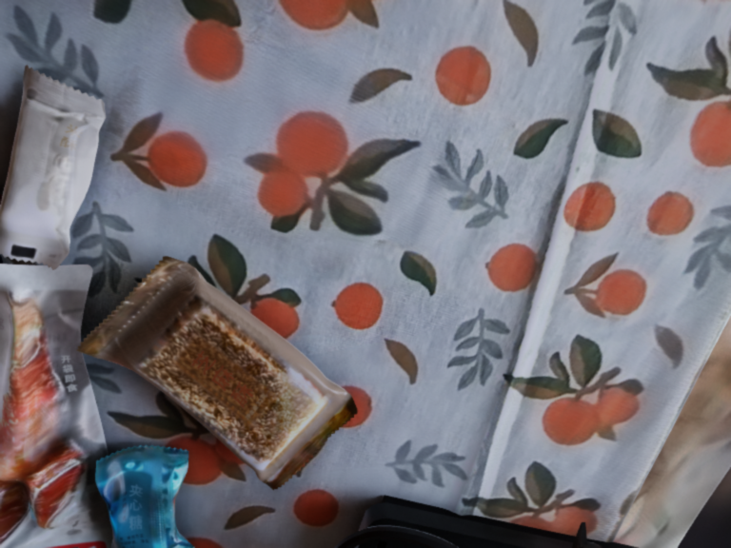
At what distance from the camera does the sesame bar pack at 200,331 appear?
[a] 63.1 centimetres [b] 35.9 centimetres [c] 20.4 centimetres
[c]
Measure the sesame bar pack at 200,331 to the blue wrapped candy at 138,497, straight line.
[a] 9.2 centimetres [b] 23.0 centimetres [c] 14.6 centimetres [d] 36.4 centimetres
[a]
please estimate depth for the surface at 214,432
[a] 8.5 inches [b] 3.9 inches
[a]
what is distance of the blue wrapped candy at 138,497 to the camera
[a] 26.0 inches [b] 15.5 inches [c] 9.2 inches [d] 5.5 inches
[c]
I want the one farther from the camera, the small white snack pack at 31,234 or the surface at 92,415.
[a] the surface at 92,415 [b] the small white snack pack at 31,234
[a]
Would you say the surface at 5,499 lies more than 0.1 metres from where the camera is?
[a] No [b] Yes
[b]
